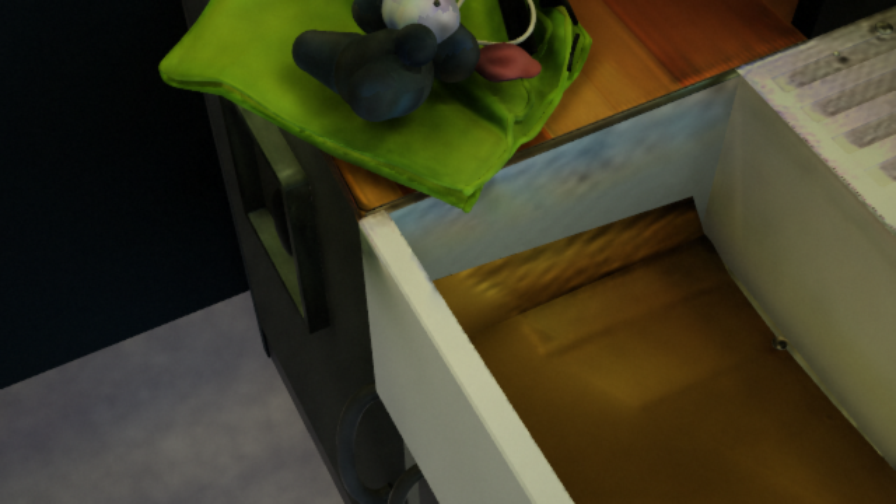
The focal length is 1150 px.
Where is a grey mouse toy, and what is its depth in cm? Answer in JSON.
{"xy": [384, 76], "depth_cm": 37.9}
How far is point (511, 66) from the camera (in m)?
0.416
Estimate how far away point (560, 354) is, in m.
0.484
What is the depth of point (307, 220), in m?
0.582
